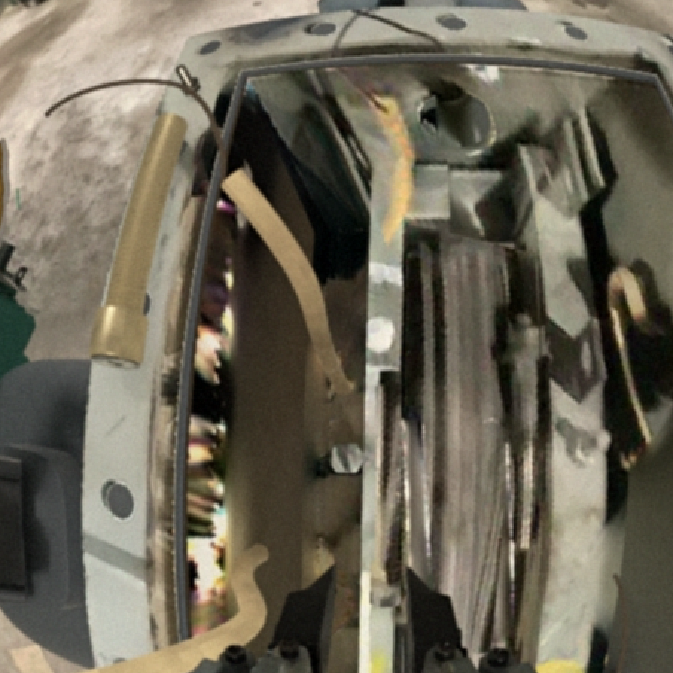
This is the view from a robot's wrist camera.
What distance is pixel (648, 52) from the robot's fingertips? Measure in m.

Approximately 0.307m.

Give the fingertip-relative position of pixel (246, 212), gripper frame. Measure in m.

0.049m to the left, then 0.139m up, then 0.007m forward.

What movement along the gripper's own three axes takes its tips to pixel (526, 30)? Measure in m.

0.087m to the right, then 0.261m up, then 0.035m forward.

